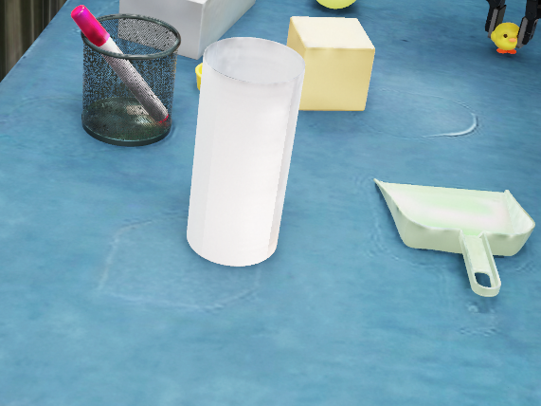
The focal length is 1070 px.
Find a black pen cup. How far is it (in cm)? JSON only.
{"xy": [117, 120], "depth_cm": 101.3}
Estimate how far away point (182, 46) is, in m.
1.140
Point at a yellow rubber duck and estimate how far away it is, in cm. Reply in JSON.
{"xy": [505, 45], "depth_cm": 122.7}
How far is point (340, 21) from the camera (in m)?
1.092
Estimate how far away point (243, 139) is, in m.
0.782
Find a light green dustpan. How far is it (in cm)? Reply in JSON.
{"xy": [431, 213], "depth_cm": 94.2}
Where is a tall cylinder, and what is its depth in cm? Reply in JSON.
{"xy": [226, 185], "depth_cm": 80.6}
